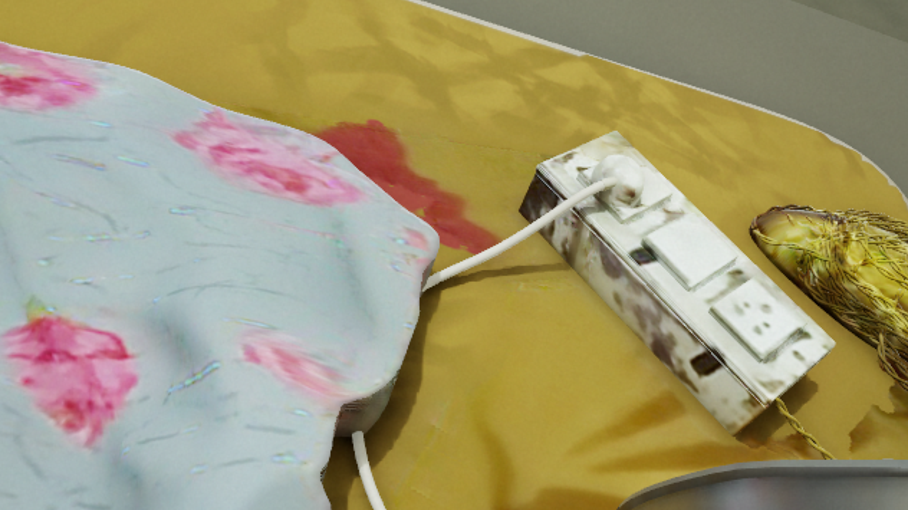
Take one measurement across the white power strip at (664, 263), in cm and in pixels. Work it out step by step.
Real size ~ 21.6 cm
Endpoints: (560, 154), (785, 391)
Apparent size = sqrt((785 - 560)**2 + (391 - 154)**2) = 327 px
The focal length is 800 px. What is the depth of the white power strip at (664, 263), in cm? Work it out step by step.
Depth = focal length * real size / apparent size = 800 * 21.6 / 327 = 52.8 cm
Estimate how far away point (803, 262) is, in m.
0.605
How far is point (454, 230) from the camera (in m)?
0.543
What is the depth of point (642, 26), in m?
0.767
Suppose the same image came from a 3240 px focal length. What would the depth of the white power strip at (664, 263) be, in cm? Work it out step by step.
Depth = focal length * real size / apparent size = 3240 * 21.6 / 327 = 214.0 cm
